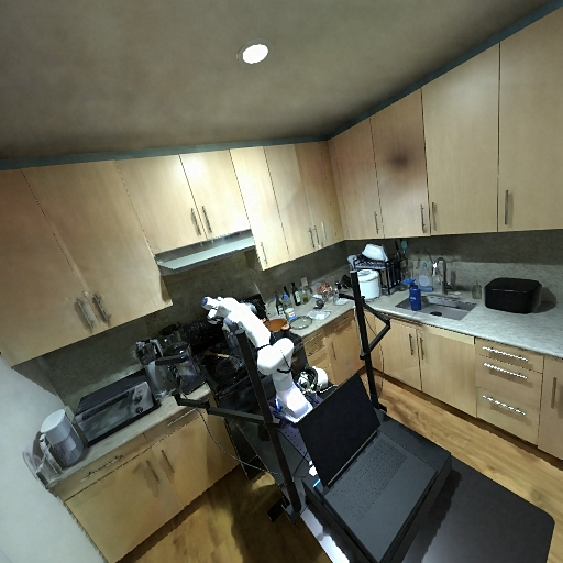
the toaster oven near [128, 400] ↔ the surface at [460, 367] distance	7.4 feet
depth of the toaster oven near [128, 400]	4.9 feet
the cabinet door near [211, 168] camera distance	5.7 feet
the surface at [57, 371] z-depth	5.4 feet
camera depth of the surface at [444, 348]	5.6 feet
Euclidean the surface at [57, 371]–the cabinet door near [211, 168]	5.9 feet
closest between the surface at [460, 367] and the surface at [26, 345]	the surface at [26, 345]
